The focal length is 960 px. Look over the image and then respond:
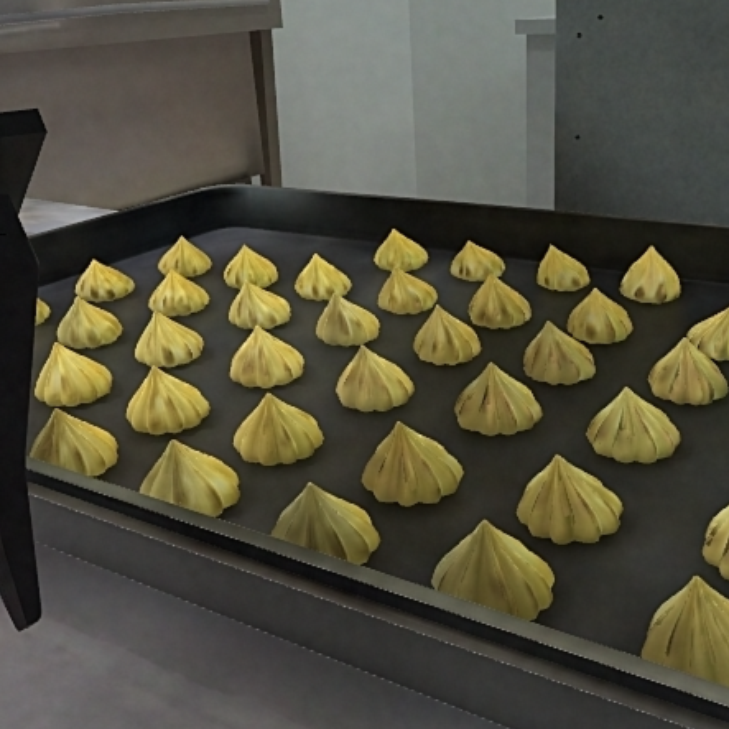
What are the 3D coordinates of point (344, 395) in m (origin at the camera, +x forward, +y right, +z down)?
(0.415, -0.008, 0.014)

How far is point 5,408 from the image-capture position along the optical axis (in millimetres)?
199

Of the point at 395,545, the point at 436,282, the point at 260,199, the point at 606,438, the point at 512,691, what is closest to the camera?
the point at 512,691

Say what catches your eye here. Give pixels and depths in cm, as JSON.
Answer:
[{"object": "yellow dough mound", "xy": [145, 413], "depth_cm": 40.6}]

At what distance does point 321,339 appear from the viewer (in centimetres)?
50.4

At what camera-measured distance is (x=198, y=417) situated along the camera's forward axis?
0.407 metres

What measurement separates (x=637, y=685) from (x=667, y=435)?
0.512 ft

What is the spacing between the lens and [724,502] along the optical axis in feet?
1.066

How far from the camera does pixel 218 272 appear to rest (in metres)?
0.638

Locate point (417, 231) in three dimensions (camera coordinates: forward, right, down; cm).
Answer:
(67.4, 3.7, -9.4)

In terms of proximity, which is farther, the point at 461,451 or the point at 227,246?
the point at 227,246

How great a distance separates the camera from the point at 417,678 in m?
0.255

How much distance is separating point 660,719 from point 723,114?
1.854ft

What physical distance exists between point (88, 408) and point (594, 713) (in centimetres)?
28.7

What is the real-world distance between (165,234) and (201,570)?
46.9cm

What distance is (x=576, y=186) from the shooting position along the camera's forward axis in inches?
30.17

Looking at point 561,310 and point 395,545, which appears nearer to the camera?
point 395,545

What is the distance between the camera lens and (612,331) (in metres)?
0.466
